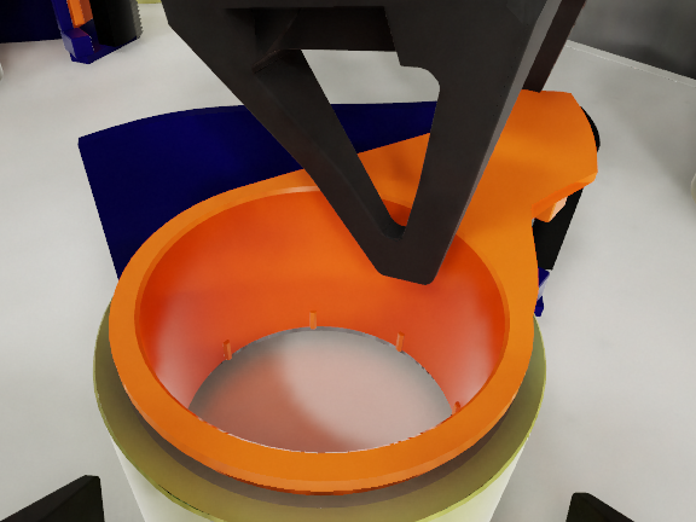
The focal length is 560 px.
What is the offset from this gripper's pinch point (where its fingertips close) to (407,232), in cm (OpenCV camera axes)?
(1.6, -5.4, 1.6)

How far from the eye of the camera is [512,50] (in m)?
0.075

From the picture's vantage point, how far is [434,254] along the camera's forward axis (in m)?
0.124

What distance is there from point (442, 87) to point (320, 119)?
0.036 m

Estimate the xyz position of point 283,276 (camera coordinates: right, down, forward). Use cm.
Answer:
(-1.8, 0.4, 15.4)

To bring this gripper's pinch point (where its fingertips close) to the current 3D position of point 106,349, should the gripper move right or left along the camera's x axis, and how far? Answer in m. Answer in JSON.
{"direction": "left", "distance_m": 0.043}

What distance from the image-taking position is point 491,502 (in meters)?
0.101

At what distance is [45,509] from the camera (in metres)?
0.088

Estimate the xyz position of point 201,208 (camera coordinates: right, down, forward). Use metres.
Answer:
(-0.034, -0.012, 0.128)

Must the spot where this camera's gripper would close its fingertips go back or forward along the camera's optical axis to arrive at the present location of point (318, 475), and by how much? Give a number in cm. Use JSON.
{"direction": "back", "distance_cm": 2.6}

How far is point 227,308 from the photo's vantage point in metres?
0.149

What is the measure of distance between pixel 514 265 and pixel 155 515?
84mm

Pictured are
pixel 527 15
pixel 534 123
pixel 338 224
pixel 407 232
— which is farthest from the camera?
pixel 534 123

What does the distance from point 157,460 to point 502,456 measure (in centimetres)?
5.7

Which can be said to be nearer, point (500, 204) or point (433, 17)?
point (433, 17)

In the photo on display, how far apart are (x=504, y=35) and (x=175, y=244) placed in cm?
7.9

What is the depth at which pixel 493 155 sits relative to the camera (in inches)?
6.04

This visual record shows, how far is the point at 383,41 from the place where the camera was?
3.61 inches

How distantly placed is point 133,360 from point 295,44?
62 millimetres

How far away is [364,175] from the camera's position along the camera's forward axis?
125 mm

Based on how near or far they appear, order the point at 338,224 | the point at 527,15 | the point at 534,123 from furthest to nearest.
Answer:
the point at 534,123 > the point at 338,224 > the point at 527,15

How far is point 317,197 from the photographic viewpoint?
0.139 metres

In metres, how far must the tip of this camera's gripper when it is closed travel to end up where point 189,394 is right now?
0.056

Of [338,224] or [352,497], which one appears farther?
[338,224]

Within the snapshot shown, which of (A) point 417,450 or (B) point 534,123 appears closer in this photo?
(A) point 417,450

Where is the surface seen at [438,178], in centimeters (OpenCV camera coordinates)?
(1.7, -1.6, 10.6)
